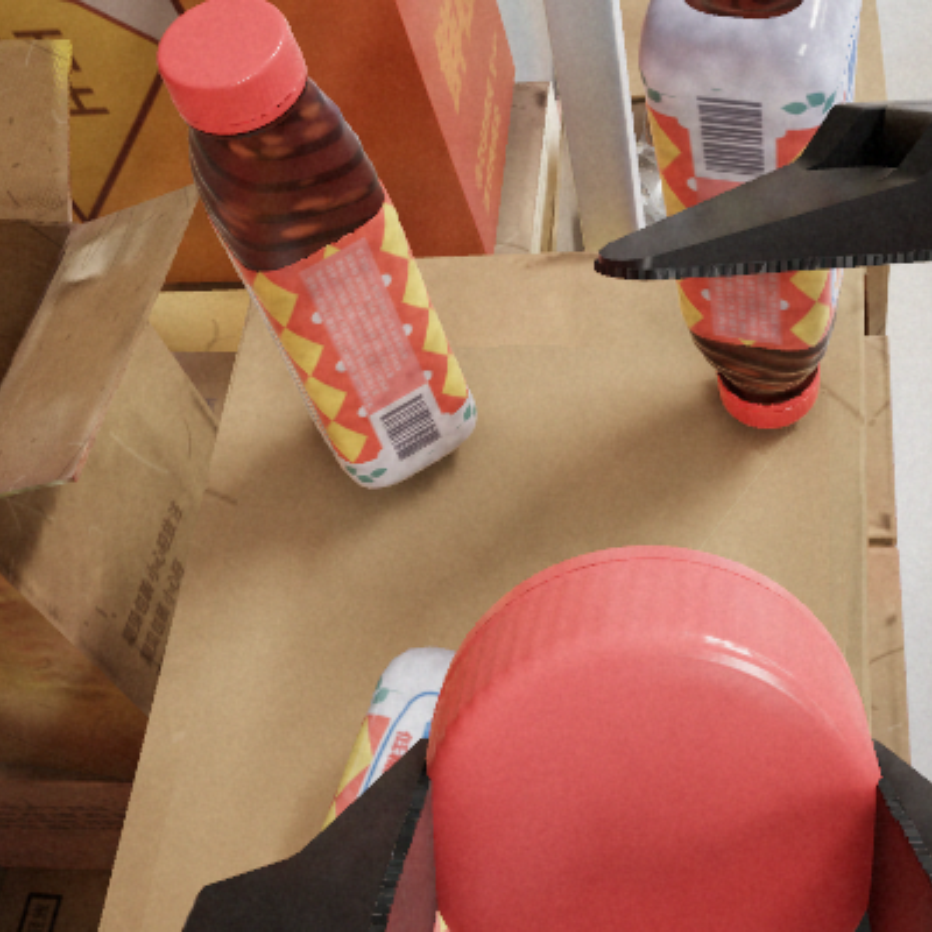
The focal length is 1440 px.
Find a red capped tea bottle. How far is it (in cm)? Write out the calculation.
Location: (357, 327)
Edge pixels: (262, 319), (407, 243)
Size in the image = √((407 − 262)² + (319 − 243)²) = 164 px
Physical size ≈ 5.4 cm
Distance = focal length × physical size ÷ size in the image = 1440 × 5.4 ÷ 164 = 47.4 cm
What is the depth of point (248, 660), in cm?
54.4
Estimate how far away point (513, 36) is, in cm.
128.4
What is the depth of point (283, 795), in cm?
51.4
